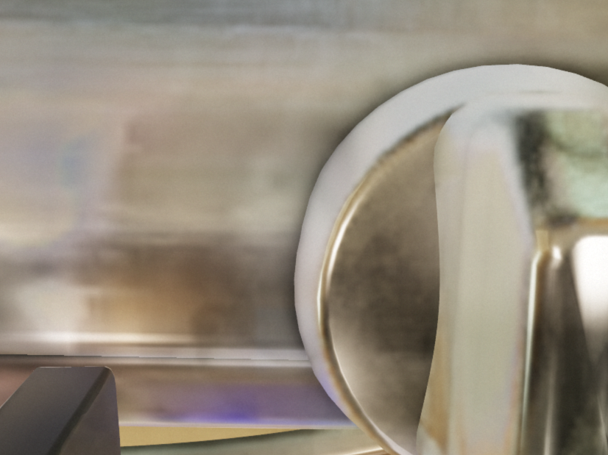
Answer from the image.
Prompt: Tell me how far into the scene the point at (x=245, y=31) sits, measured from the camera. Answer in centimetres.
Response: 9 centimeters, roughly.

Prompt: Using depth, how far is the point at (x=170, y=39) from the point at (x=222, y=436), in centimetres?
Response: Roughly 93 centimeters.

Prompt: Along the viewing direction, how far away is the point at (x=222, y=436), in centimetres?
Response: I'd estimate 96 centimeters.

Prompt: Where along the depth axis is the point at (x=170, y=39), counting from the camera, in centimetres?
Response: About 9 centimeters from the camera.

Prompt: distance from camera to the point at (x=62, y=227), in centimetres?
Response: That's 9 centimeters.

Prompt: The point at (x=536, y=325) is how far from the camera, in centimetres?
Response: 6 centimeters from the camera.

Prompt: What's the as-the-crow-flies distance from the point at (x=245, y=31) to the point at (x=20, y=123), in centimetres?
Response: About 3 centimeters apart.

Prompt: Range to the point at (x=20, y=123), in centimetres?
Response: The point at (x=20, y=123) sits about 9 centimeters away.

